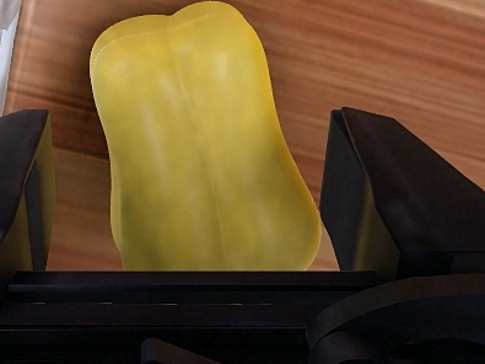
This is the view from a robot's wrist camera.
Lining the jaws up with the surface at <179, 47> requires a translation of 0.2 centimetres left and 1.9 centimetres up.
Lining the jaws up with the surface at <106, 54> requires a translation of 1.6 centimetres left and 1.6 centimetres up.
